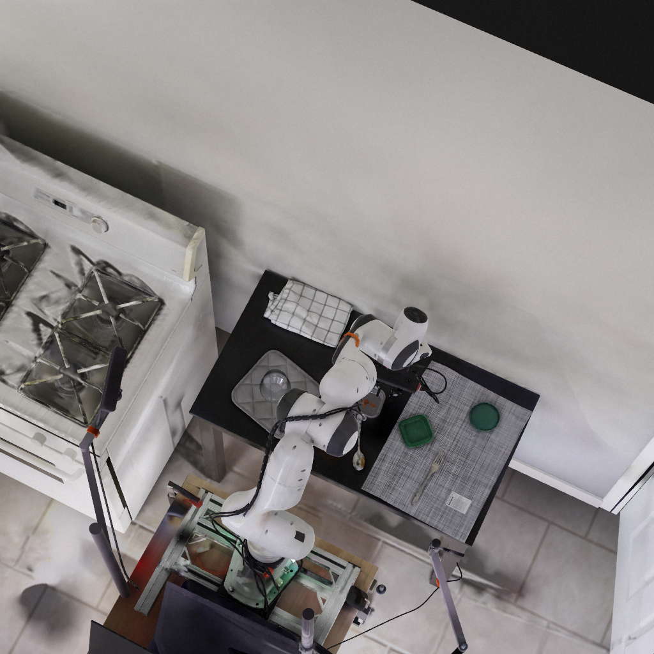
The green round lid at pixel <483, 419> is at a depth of 14.8 feet.
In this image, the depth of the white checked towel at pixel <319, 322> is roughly 15.0 feet.
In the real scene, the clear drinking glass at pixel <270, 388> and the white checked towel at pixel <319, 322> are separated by 0.8 feet, point to point.
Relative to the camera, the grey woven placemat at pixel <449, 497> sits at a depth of 14.5 feet.
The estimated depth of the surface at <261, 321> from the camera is 15.1 feet.
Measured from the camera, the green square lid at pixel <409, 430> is 14.7 feet away.
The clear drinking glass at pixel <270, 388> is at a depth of 14.8 feet.
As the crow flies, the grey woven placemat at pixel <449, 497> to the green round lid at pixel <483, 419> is 0.8 feet.
